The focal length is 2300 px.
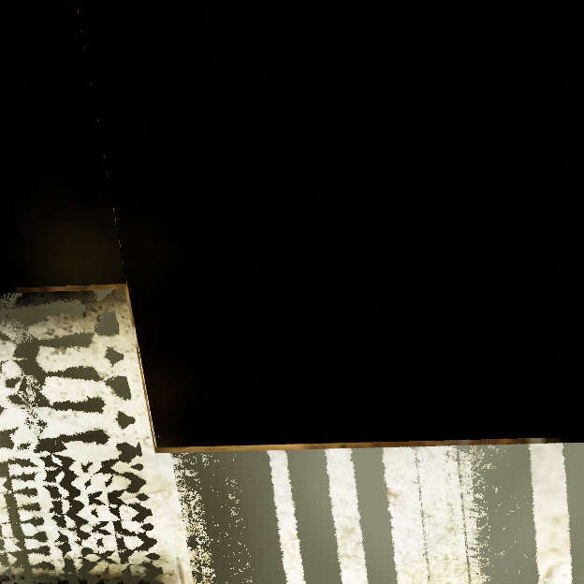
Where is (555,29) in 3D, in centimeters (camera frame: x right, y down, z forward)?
(43.5, -43.4, 379.6)

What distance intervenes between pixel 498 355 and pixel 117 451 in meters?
0.762

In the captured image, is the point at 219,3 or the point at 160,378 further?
the point at 160,378

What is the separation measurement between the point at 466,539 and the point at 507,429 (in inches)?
10.29

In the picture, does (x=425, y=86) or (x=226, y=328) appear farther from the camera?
(x=226, y=328)

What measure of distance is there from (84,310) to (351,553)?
0.725m

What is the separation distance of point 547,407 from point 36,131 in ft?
3.464

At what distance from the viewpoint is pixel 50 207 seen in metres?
4.094

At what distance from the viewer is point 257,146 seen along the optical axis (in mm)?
3980

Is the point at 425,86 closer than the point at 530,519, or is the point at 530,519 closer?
the point at 425,86

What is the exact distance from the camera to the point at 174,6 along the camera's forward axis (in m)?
3.851

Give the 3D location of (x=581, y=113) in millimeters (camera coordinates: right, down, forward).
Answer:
(489, -301, 3876)

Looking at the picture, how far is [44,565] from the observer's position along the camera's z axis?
4.527 meters

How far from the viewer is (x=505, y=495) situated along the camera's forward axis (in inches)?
169.58

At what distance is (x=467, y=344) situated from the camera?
4.155 m

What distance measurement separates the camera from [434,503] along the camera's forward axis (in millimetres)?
4358

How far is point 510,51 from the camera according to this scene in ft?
12.555

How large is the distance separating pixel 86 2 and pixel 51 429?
0.907 m

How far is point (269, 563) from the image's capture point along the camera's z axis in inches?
175.63

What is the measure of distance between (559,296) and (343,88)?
1.812ft

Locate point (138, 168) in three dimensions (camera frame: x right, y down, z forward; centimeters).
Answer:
(-27.0, -21.6, 403.1)
